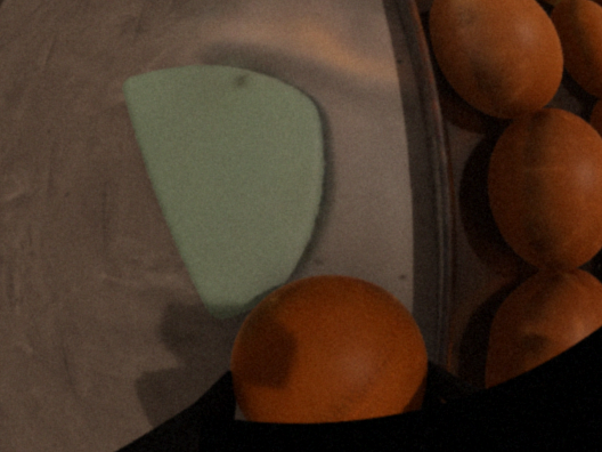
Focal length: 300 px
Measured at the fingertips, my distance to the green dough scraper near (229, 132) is 13.8 cm.
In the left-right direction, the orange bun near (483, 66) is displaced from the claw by 8.3 cm right.
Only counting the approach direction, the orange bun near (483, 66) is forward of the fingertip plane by 4.2 cm.
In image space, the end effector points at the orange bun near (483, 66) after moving up.
